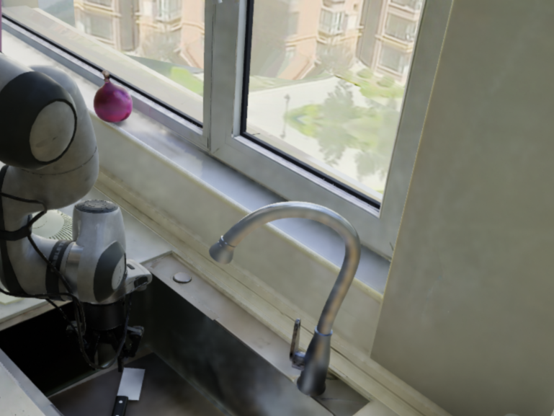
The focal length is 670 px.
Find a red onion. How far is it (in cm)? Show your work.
Position in the image: (109, 99)
Endpoints: (96, 113), (122, 86)
Apparent size = sqrt((122 - 96)**2 + (113 - 86)**2) = 37 px
Real size ~ 8.9 cm
Distance = focal length * real size / apparent size = 670 * 8.9 / 37 = 161.2 cm
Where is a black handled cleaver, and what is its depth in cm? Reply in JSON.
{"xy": [131, 378], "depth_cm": 146.7}
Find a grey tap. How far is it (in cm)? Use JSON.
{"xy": [313, 376], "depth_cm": 118.9}
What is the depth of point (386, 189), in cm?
119.0
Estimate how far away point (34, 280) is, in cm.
103.7
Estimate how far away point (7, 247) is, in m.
1.000
